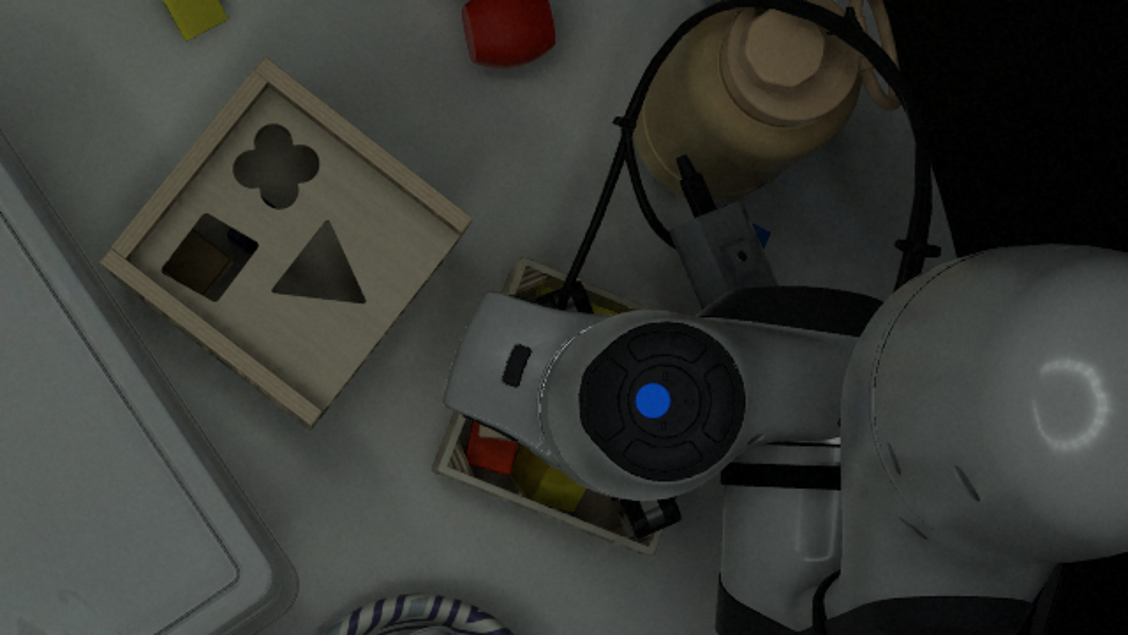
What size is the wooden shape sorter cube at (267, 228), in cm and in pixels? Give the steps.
True size ≈ 14.1 cm
Endpoints: (180, 160), (392, 326)
Size in the image = sqrt((392 - 180)^2 + (326 - 160)^2) = 269 px
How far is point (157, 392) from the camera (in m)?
1.16
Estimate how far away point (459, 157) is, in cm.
132.2
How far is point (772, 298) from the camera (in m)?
1.01
